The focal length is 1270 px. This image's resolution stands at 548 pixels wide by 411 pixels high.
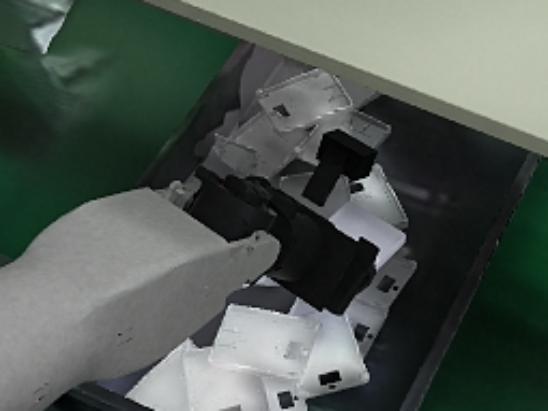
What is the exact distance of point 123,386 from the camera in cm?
119.4

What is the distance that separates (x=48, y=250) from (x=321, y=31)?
0.23 m

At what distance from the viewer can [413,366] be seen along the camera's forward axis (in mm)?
1191

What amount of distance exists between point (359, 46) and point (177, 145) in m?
0.48

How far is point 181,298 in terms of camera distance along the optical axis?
87.3 centimetres

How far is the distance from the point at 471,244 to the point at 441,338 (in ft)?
0.62

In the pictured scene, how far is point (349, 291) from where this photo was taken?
105.5 cm

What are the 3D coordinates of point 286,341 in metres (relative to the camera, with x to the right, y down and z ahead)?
(0.012, 0.124, 1.163)

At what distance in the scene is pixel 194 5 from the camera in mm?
877

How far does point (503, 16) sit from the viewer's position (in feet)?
2.81

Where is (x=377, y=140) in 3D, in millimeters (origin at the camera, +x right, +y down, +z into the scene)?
(108, -68, 1341)

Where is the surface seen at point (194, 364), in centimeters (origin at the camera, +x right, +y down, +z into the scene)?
(-7.3, 14.5, 115.6)

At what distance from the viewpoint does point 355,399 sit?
117.1 cm

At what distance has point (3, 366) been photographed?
0.77 metres

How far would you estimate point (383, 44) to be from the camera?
84.3cm

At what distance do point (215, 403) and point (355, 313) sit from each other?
0.18m
